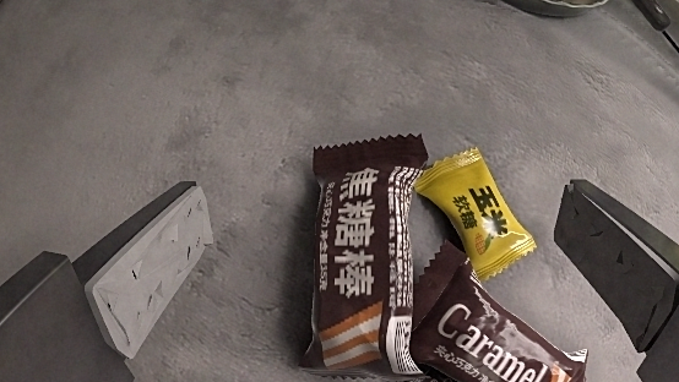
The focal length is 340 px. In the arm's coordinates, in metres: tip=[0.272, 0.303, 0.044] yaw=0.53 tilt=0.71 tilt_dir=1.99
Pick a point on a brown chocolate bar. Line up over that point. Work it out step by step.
Brown chocolate bar: pixel (364, 266)
Going straight down, the gripper lands at: (375, 236)
Offset right in the picture ≈ -0.003 m
Offset up in the picture ≈ -0.007 m
Picture right, in the arm's axes = (cos(yaw), sin(yaw)) = (cos(0.53), sin(0.53)) = (0.863, 0.506)
Picture up, in the arm's axes = (-sin(yaw), cos(yaw)) = (-0.506, 0.863)
Move = offset right · picture right + offset up · picture up = -0.003 · (0.863, 0.506) + (-0.007) · (-0.506, 0.863) = (0.001, -0.008) m
Target = tip + move = (0.272, 0.303) + (0.001, -0.008) = (0.273, 0.295) m
Distance to move = √(0.001² + (-0.008)²) = 0.008 m
Lined up to begin with (within 0.02 m)? 0.008 < 0.02, so yes
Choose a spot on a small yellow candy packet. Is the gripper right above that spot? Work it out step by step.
Small yellow candy packet: pixel (473, 214)
Going straight down, the gripper lands at: (375, 236)
Offset right in the picture ≈ 0.037 m
Offset up in the picture ≈ 0.011 m
Picture right, in the arm's axes = (cos(yaw), sin(yaw)) = (cos(0.53), sin(0.53)) = (0.863, 0.506)
Picture up, in the arm's axes = (-sin(yaw), cos(yaw)) = (-0.506, 0.863)
Move = offset right · picture right + offset up · picture up = 0.037 · (0.863, 0.506) + 0.011 · (-0.506, 0.863) = (0.026, 0.028) m
Target = tip + move = (0.272, 0.303) + (0.026, 0.028) = (0.298, 0.331) m
Distance to move = √(0.026² + 0.028²) = 0.038 m
Lined up (within 0.02 m)? 0.038 ≥ 0.02, so no
